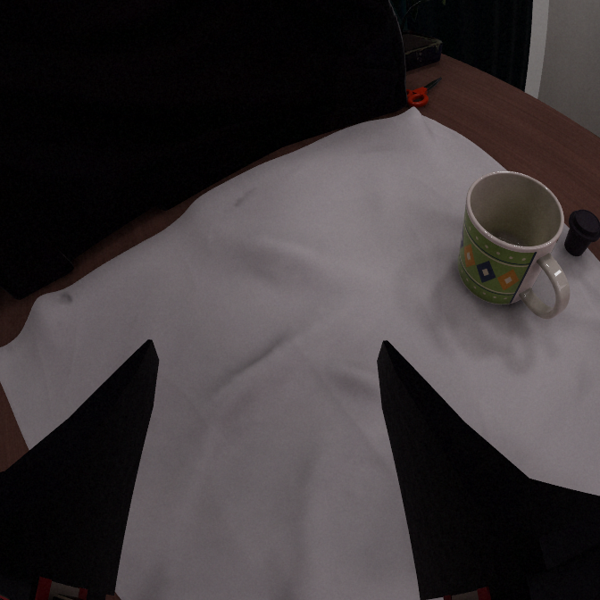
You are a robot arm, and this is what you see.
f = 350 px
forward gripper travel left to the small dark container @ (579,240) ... 5.6 inches
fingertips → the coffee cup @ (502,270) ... 8.2 inches
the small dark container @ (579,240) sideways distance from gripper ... right: 11.2 inches
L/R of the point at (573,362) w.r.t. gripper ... right
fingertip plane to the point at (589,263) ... 5.4 inches
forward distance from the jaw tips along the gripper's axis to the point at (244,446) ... 2.1 inches
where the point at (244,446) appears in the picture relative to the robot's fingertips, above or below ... below
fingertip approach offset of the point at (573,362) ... 2.2 inches
